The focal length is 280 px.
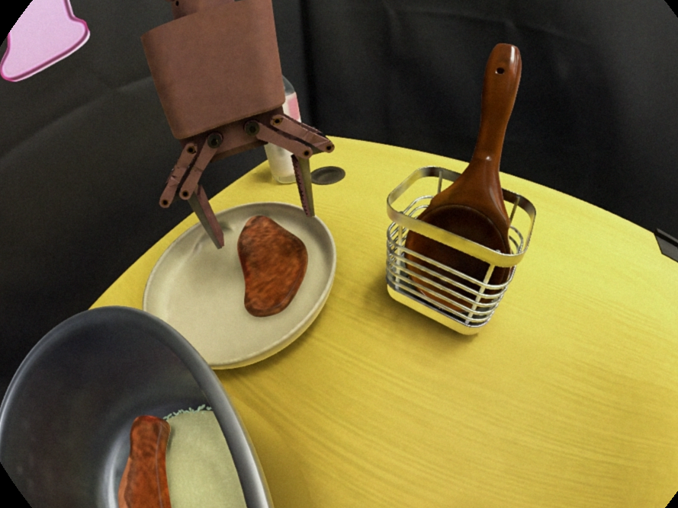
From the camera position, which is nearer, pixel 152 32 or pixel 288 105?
pixel 152 32

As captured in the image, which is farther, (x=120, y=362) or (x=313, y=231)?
(x=313, y=231)

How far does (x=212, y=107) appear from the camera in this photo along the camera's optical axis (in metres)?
0.152

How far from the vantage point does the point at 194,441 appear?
153 millimetres

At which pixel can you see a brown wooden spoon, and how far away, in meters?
[481,212], 0.171 meters

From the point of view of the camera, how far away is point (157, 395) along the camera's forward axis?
0.580ft

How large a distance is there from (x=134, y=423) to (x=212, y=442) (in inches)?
2.68

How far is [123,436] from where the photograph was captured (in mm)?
154

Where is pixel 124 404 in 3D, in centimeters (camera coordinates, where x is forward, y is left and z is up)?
(16.0, 17.9, -12.4)

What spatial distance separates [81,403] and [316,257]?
0.843ft

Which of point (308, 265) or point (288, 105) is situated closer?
point (308, 265)

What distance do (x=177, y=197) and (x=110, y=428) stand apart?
207mm

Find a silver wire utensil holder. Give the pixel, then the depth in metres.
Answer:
[406,295], 0.221 metres

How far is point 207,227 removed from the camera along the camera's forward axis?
219 millimetres

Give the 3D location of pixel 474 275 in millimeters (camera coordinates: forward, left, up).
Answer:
(219, -116, -18)

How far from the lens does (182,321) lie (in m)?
0.243

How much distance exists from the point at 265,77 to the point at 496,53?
161mm

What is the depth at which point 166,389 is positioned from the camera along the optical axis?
0.177 m

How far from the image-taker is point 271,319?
0.779 ft

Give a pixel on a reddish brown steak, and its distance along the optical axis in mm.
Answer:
[279,276], 258 mm
